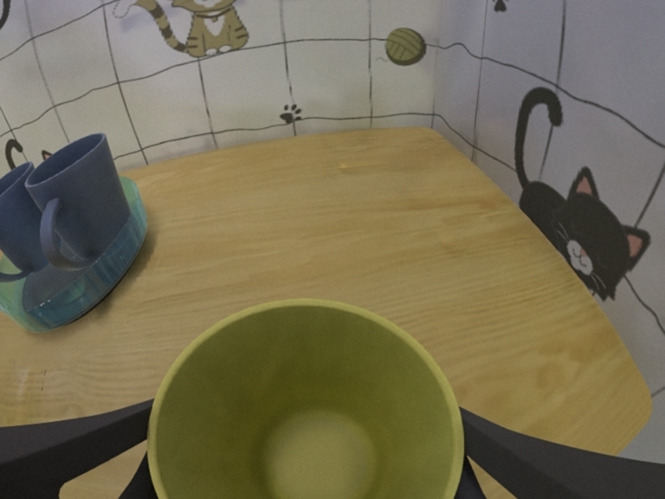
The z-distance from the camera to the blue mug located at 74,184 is 16.7 centimetres.
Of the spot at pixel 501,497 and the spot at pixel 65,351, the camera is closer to the spot at pixel 501,497.
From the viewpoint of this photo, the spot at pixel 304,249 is 25.9 centimetres away.
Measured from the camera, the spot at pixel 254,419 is 12.9 centimetres away.
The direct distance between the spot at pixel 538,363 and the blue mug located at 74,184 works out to 37.3 centimetres.
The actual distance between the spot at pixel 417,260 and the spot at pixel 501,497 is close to 19.3 centimetres.
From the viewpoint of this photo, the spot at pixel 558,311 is 20.1 centimetres away.
